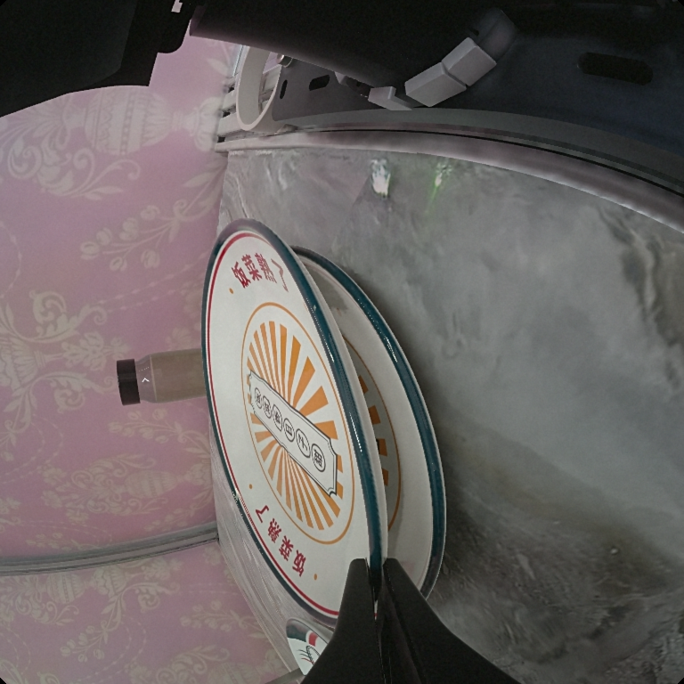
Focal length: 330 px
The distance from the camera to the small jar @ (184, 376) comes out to 27 centimeters.
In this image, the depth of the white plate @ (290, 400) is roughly 15 centimeters.
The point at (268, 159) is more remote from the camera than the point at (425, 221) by 9 centimeters.
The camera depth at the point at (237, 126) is 25 centimeters.
